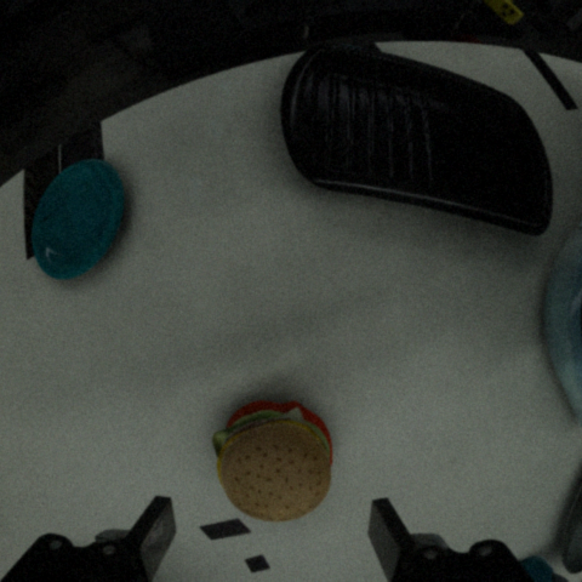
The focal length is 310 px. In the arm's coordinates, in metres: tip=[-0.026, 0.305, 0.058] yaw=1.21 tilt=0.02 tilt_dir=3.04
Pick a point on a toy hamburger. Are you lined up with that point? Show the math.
Toy hamburger: at (263, 448)
Going straight down, the gripper lands at: (271, 485)
Gap right in the picture ~ -0.004 m
Gap up in the picture ~ 0.020 m
Picture right, in the arm's axes = (cos(yaw), sin(yaw)) = (cos(1.21), sin(1.21)) = (0.353, 0.936)
Picture up, in the arm's axes = (-sin(yaw), cos(yaw)) = (-0.936, 0.353)
Move = gap right * picture right + gap up * picture up = -0.004 * (0.353, 0.936) + 0.020 * (-0.936, 0.353) = (-0.020, 0.003) m
Goal = tip + move = (-0.026, 0.305) + (-0.020, 0.003) = (-0.046, 0.308) m
Distance to move = sqrt((-0.020)**2 + 0.003**2) = 0.02022 m
Lined up (within 0.02 m)? 0.02022 >= 0.02, so no
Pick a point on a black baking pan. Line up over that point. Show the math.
Black baking pan: at (330, 118)
Going straight down, the gripper lands at: (271, 485)
Gap right in the picture ~ 0.046 m
Gap up in the picture ~ 0.251 m
Picture right, in the arm's axes = (cos(yaw), sin(yaw)) = (cos(1.21), sin(1.21)) = (0.353, 0.936)
Picture up, in the arm's axes = (-sin(yaw), cos(yaw)) = (-0.936, 0.353)
Move = gap right * picture right + gap up * picture up = 0.046 * (0.353, 0.936) + 0.251 * (-0.936, 0.353) = (-0.219, 0.132) m
Goal = tip + move = (-0.026, 0.305) + (-0.219, 0.132) = (-0.245, 0.437) m
Distance to move = sqrt((-0.219)**2 + 0.132**2) = 0.256 m
Lined up before moving (within 0.02 m)? 0.256 >= 0.02, so no
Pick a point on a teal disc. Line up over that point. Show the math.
Teal disc: at (74, 233)
Going straight down, the gripper lands at: (271, 485)
Gap right in the picture ~ -0.167 m
Gap up in the picture ~ 0.156 m
Picture right, in the arm's axes = (cos(yaw), sin(yaw)) = (cos(1.21), sin(1.21)) = (0.353, 0.936)
Picture up, in the arm's axes = (-sin(yaw), cos(yaw)) = (-0.936, 0.353)
Move = gap right * picture right + gap up * picture up = -0.167 * (0.353, 0.936) + 0.156 * (-0.936, 0.353) = (-0.205, -0.101) m
Goal = tip + move = (-0.026, 0.305) + (-0.205, -0.101) = (-0.231, 0.204) m
Distance to move = sqrt((-0.205)**2 + (-0.101)**2) = 0.229 m
Lined up before moving (within 0.02 m)? 0.229 >= 0.02, so no
